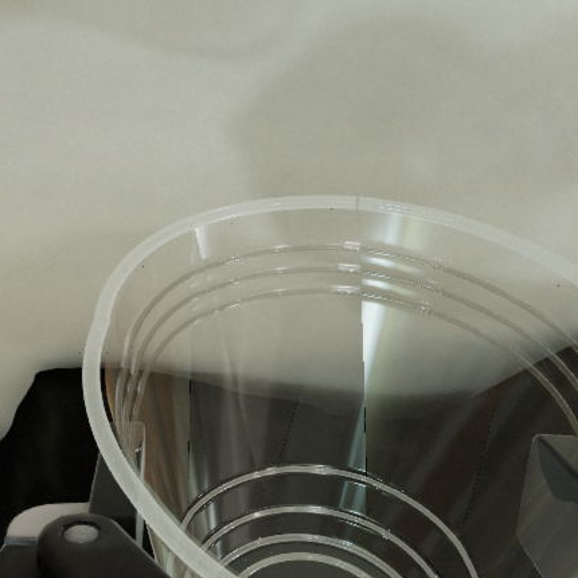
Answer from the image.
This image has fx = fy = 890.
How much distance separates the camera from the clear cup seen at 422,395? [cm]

18.3 cm.

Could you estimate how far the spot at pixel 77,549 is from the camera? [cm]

10.7 cm.

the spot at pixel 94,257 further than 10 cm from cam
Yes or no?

Yes.

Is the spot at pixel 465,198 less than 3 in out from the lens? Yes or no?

No.

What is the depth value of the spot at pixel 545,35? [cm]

16.9 cm.

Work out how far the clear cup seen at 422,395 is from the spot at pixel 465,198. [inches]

2.1 in.

